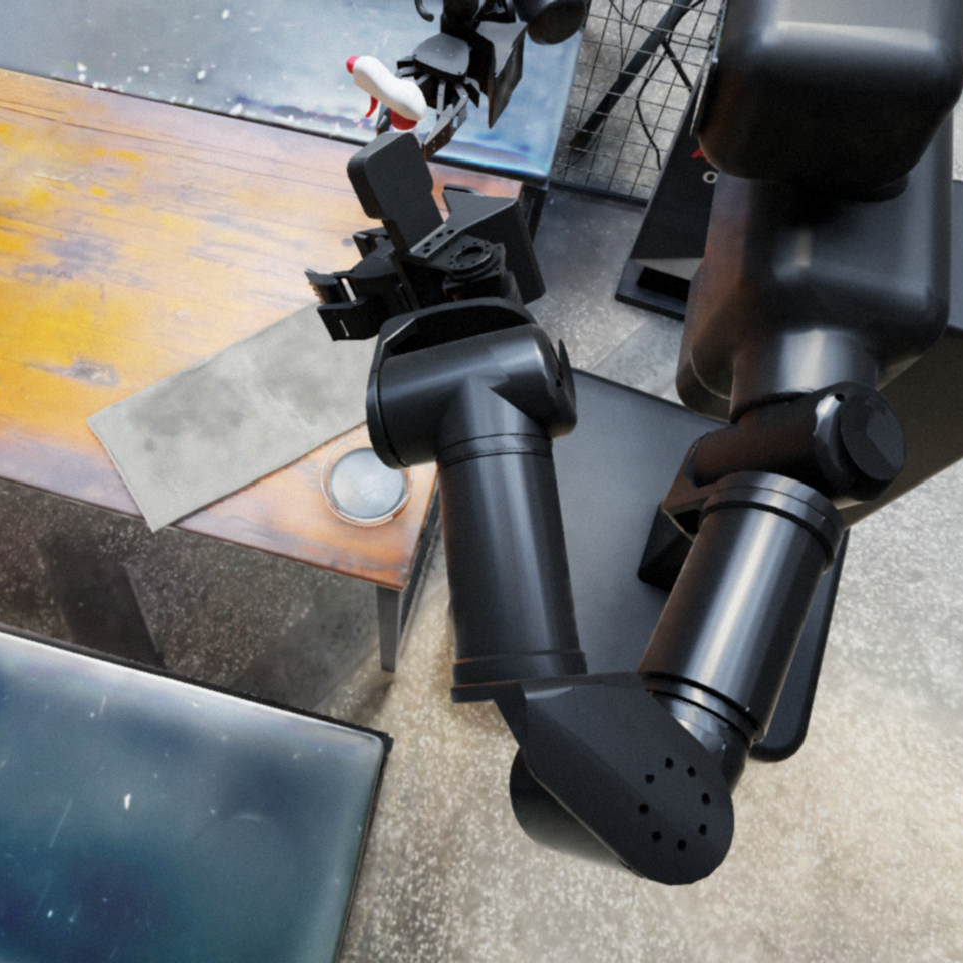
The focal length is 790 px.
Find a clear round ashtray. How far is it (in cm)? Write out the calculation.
Pixel: (349, 496)
Edge pixels: (327, 455), (402, 511)
Span in the image = sqrt((402 - 327)^2 + (511 - 455)^2) = 94 px
True span: about 11.2 cm
Depth = focal length * true span / span in the image = 790 * 11.2 / 94 = 94.1 cm
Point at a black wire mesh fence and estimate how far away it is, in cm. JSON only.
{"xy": [630, 199], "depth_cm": 197.2}
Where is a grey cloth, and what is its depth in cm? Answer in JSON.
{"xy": [207, 414], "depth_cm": 97.6}
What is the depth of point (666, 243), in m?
1.68
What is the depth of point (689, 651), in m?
0.49
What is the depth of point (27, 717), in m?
1.07
